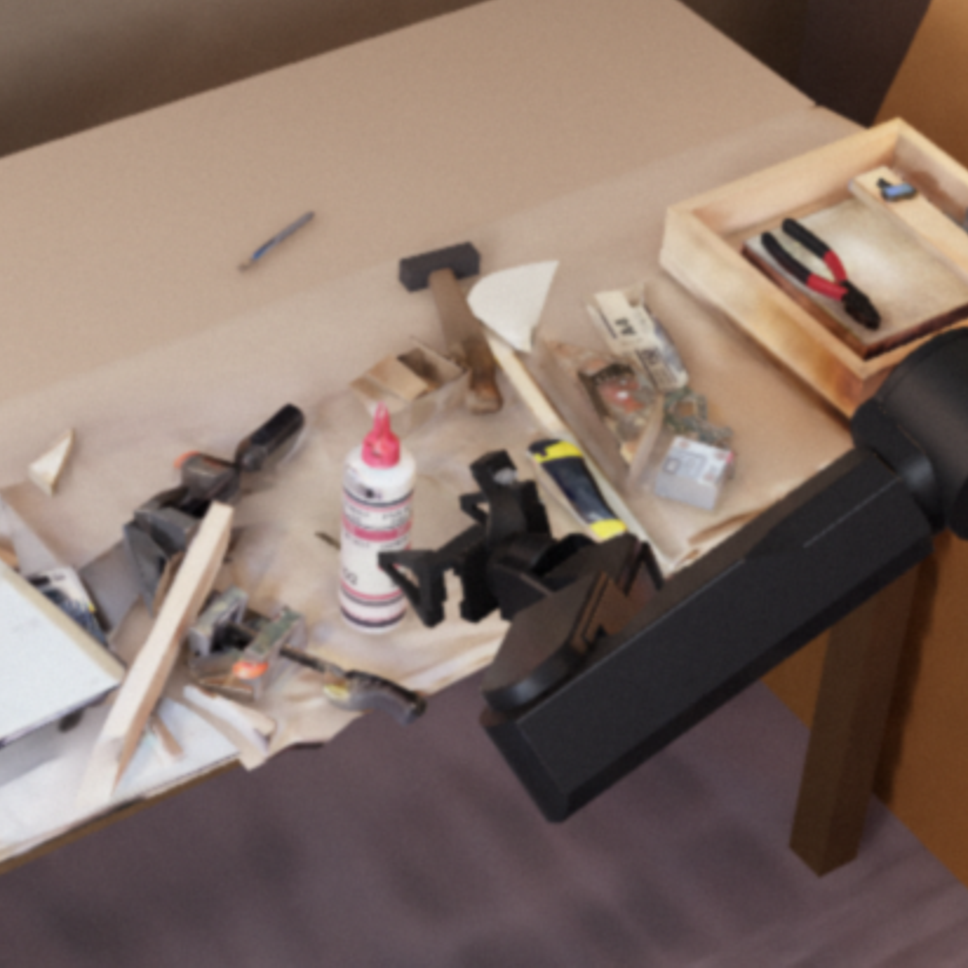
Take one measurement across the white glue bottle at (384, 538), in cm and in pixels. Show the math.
Actual span ≈ 6.0 cm
Edge pixels: (340, 536), (411, 540)
Span in the image = √((411 − 340)² + (540 − 536)²) = 71 px
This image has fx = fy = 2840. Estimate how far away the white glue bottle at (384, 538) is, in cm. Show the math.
Depth = focal length × actual span / span in the image = 2840 × 6.0 / 71 = 240.0 cm
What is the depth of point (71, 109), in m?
3.675
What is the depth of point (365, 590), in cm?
245.8
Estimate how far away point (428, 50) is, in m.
3.219
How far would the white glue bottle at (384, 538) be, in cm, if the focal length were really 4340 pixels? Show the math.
Depth = focal length × actual span / span in the image = 4340 × 6.0 / 71 = 366.8 cm
